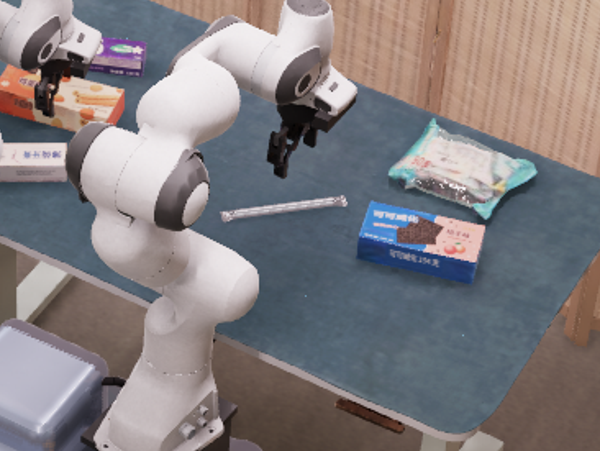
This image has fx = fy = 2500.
What's the 3D distance the clear plastic wrapped straw near <323, 204> to point <450, 261> (feet)? Leave out the unit. 0.9
What's the z-distance of the blue cookie box near <438, 241> from the camera (feet)? Leave out the unit. 14.3
So how far is point <409, 223> from the blue cookie box near <438, 241> (feet)? Leave out the unit. 0.2
distance from camera to point <574, 92> (feet)? Leave out the unit. 16.3
Compare the depth of point <597, 100> and point <7, 353>; which is closer to the camera? point <7, 353>
